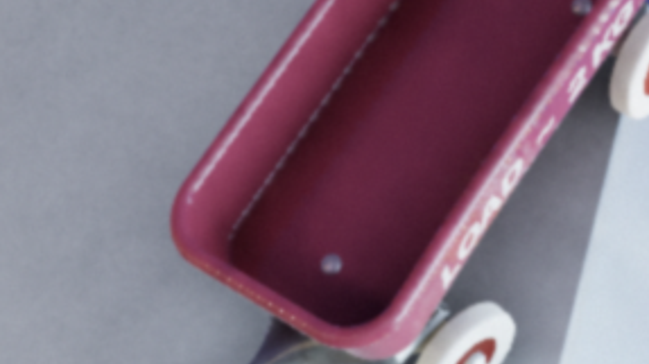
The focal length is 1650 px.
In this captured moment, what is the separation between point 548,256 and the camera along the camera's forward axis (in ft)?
0.99

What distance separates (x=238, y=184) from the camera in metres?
0.29

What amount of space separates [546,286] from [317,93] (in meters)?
0.06

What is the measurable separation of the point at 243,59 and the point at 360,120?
5.5 centimetres

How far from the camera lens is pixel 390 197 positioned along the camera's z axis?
28.9 cm

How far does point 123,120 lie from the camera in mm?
348

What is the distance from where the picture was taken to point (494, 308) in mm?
285

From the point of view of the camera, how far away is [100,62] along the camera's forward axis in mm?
356

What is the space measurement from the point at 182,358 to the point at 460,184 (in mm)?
70

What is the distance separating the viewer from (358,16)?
298mm

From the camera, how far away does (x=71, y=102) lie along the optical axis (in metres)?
0.35

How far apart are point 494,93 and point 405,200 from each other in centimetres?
2.5

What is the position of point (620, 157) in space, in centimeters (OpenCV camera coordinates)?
(5.7, -0.5, 31.8)

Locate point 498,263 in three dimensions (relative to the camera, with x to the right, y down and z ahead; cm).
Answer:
(3.2, 1.5, 30.6)

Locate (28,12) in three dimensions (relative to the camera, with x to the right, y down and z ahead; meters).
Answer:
(-0.065, -0.037, 0.369)

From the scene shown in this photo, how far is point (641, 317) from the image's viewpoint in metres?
0.35
